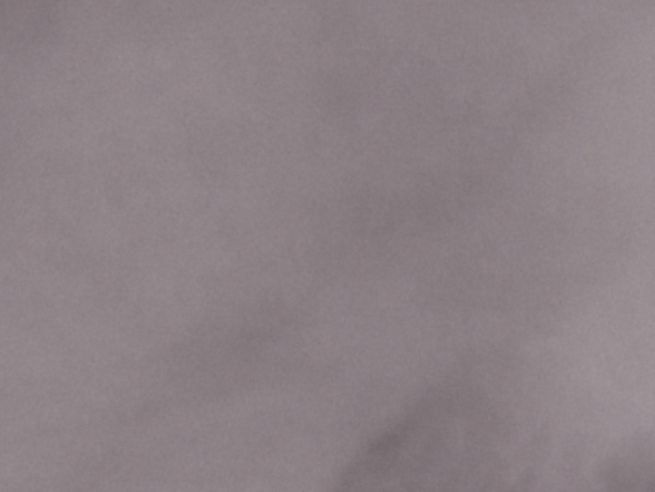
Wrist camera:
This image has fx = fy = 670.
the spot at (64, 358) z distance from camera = 286mm
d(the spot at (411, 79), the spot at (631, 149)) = 79mm
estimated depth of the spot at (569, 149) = 226mm
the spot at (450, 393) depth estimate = 242mm
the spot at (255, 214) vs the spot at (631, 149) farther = The spot at (255, 214)
